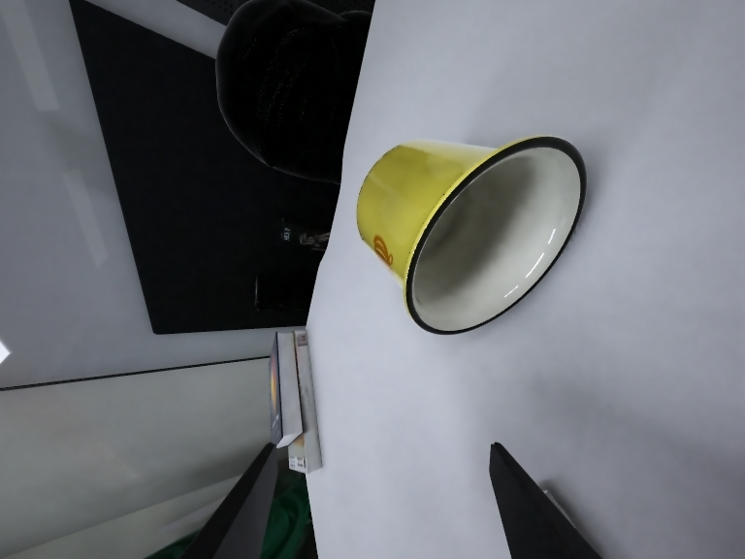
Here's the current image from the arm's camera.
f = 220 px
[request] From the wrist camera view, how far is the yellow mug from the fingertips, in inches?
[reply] roughly 5.6 in
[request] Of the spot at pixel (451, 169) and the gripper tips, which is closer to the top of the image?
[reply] the spot at pixel (451, 169)
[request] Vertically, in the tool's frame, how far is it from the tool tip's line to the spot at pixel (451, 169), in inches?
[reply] 4.0 in up
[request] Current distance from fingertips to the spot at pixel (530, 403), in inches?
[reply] roughly 4.3 in
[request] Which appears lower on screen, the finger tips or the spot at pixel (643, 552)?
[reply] the spot at pixel (643, 552)
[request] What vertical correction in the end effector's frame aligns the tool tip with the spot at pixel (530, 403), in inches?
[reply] 0.9 in down
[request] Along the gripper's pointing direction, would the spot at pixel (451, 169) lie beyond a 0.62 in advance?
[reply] yes
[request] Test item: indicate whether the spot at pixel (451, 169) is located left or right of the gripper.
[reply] right
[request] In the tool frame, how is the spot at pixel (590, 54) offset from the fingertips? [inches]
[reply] 4.3 in right / 6.7 in up / 2.4 in forward
